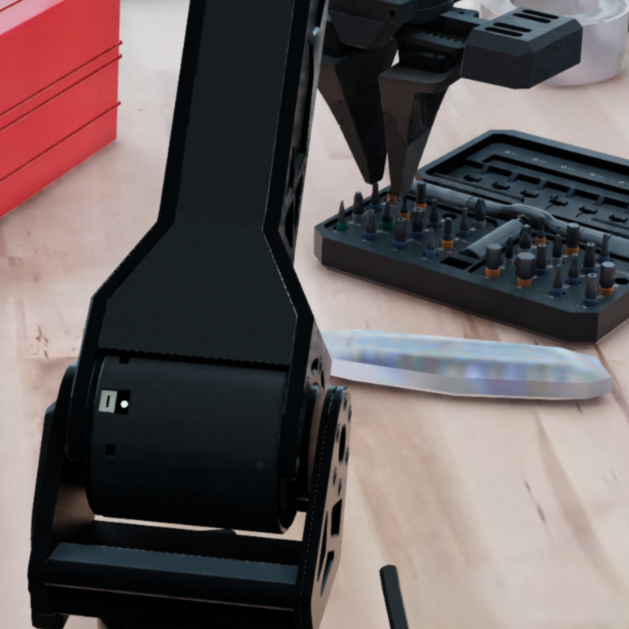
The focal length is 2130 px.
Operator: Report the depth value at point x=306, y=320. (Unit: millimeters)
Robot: 622 millimetres
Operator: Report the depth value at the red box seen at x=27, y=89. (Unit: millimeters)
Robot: 1108 millimetres
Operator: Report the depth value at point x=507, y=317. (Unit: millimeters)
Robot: 1005 millimetres
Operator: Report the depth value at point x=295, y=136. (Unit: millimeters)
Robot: 669 millimetres
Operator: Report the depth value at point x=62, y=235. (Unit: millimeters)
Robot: 1101 millimetres
